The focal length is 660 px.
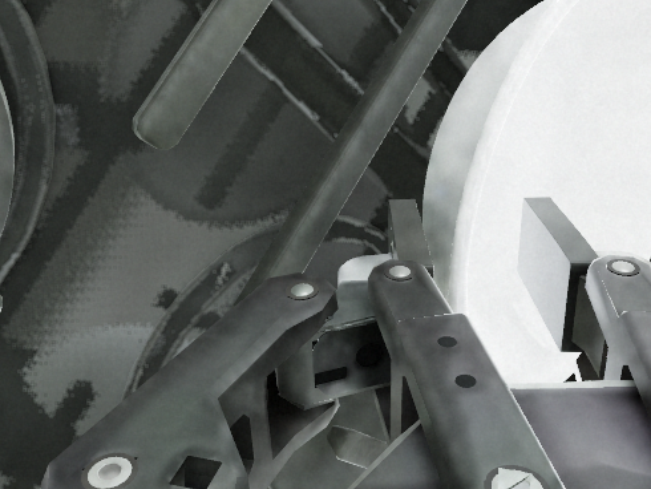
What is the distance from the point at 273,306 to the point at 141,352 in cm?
12.5

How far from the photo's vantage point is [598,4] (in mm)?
188

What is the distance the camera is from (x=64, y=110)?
0.18 m

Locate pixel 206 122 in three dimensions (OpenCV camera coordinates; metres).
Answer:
(-0.038, -0.040, 0.213)

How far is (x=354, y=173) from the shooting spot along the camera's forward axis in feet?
0.56

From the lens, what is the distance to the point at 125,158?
7.85 inches

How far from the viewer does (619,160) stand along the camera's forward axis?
235 millimetres

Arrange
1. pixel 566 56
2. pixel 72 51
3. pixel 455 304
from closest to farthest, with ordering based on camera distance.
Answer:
pixel 455 304, pixel 72 51, pixel 566 56

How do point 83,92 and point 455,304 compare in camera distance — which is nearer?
point 455,304

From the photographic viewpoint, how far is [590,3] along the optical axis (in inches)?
7.31

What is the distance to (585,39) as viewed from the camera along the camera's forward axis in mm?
205

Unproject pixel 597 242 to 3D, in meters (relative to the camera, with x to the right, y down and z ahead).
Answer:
(0.100, -0.001, 0.240)

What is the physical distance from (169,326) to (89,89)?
83mm

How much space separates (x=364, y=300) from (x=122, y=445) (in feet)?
0.18

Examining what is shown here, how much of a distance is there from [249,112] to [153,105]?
92 millimetres

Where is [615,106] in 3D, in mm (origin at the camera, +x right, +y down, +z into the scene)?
(102, -49, 227)

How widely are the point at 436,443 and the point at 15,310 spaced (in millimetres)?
152

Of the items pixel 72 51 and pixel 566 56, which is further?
pixel 566 56

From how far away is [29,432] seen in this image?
0.21m

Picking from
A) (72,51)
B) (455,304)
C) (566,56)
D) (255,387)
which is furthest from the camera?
(566,56)

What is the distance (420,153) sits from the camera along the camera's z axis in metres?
0.26

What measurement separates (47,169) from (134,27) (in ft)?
0.15

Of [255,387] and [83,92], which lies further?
[83,92]
